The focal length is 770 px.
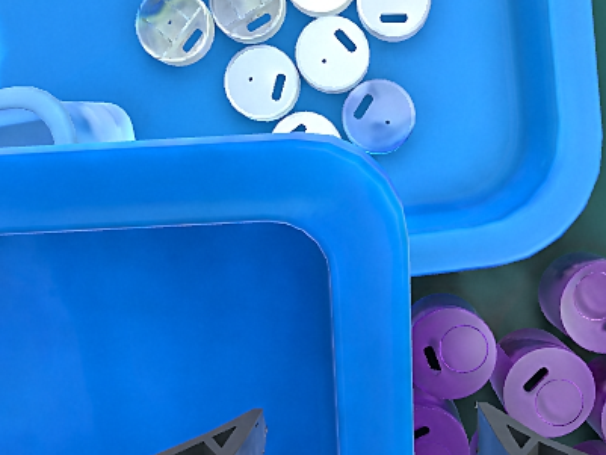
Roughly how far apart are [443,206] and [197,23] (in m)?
0.097

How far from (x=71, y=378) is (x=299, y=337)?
5.3 cm

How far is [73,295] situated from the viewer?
175 millimetres

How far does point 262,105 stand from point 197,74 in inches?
1.01

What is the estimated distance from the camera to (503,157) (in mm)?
244

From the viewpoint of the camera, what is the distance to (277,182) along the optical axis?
0.106 meters

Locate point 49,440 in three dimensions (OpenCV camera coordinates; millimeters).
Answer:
(-59, 50, 184)

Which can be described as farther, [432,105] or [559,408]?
[432,105]

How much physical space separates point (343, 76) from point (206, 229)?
9.0cm

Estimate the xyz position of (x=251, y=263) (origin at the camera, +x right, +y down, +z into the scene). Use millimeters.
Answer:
(-11, 8, 170)

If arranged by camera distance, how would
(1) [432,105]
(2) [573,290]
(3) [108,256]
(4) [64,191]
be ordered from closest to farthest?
(4) [64,191] < (3) [108,256] < (2) [573,290] < (1) [432,105]

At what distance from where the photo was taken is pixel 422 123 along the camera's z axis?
0.246m

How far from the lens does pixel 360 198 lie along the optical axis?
0.105 m

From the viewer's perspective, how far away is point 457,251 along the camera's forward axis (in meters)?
0.221

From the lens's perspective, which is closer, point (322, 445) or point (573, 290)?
point (322, 445)

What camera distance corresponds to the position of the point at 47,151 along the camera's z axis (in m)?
0.109

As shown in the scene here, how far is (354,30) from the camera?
0.238 meters
